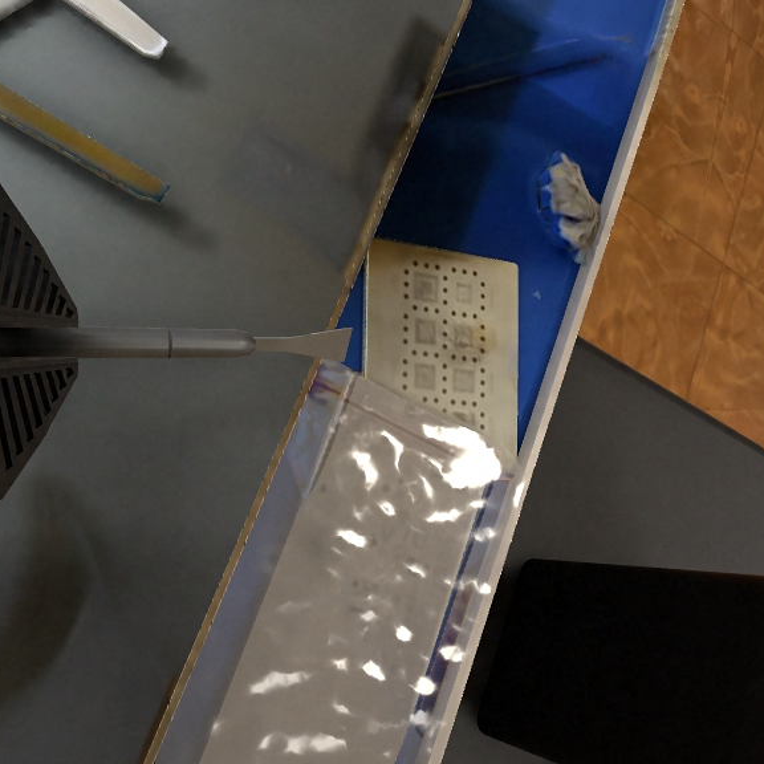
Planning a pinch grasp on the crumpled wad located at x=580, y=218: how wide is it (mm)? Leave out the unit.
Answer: 24
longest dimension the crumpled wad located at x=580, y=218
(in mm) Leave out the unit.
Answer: 45
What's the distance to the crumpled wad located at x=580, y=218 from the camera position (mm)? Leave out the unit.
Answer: 417
